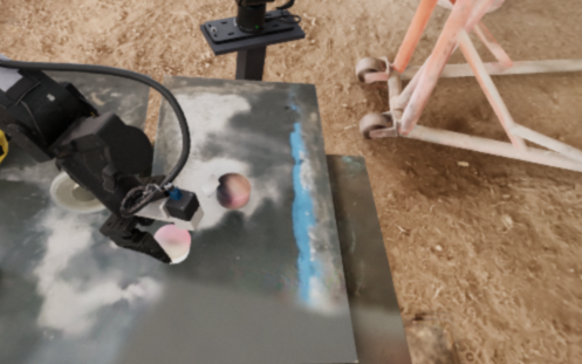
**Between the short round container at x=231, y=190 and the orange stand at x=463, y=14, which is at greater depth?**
The orange stand is further away.

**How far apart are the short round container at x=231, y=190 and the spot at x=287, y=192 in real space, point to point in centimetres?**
approx 10.6cm

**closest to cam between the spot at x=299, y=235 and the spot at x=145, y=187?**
The spot at x=145, y=187 is closer to the camera.

